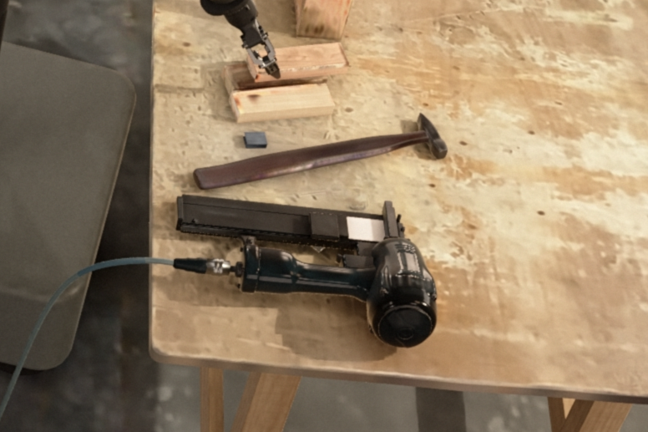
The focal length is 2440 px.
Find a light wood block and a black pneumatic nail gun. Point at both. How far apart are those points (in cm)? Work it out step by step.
Light wood block: pixel (266, 109), depth: about 373.6 cm
Black pneumatic nail gun: pixel (395, 287), depth: about 345.5 cm
Difference in the image plane: about 32.0 cm
Depth difference = 373.6 - 345.5 = 28.1 cm
Straight-line distance = sqrt(difference in the image plane^2 + depth difference^2) = sqrt(32.0^2 + 28.1^2) = 42.6 cm
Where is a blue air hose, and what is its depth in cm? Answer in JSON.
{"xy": [164, 261], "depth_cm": 345.6}
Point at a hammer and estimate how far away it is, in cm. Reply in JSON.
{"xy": [275, 166], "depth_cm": 366.2}
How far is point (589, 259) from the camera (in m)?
3.720
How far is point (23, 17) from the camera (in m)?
4.852
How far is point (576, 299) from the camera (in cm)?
365.7
